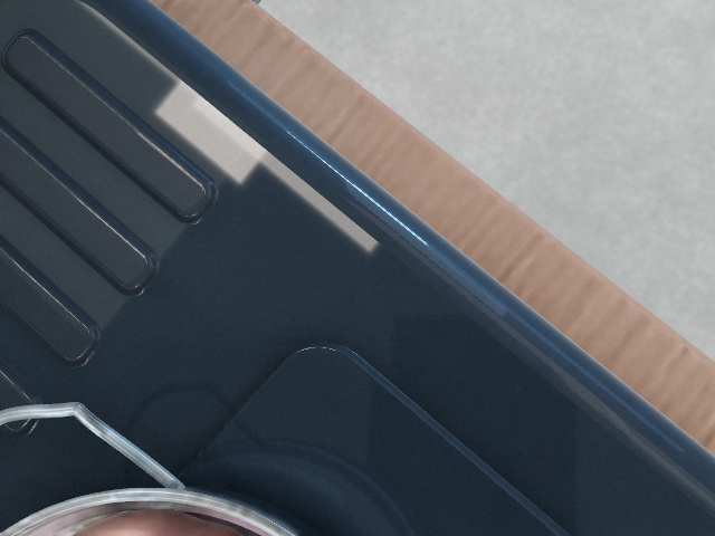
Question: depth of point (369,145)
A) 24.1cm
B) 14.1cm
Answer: A

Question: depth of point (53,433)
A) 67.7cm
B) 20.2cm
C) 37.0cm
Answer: B

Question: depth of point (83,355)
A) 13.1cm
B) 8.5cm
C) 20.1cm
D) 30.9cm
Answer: C

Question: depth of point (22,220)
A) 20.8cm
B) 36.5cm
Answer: A

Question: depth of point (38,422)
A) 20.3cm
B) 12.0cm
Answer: A

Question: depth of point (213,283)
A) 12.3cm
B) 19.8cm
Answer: B

